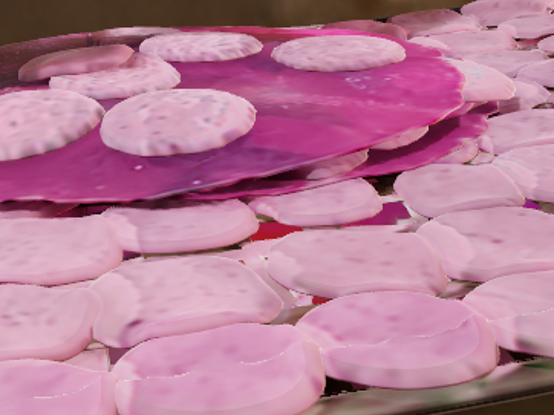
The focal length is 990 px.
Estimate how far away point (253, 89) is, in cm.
58.9
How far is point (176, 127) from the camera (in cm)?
50.2
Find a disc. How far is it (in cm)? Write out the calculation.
Location: (236, 357)
Opposite edges: (114, 392), (324, 366)
Size in pixels = sqrt((324 - 114)^2 + (392 - 366)^2) = 212 px
True size: about 6.9 cm
Depth = focal length * true size / size in pixels = 990 * 6.9 / 212 = 32.2 cm
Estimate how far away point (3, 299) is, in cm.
39.5
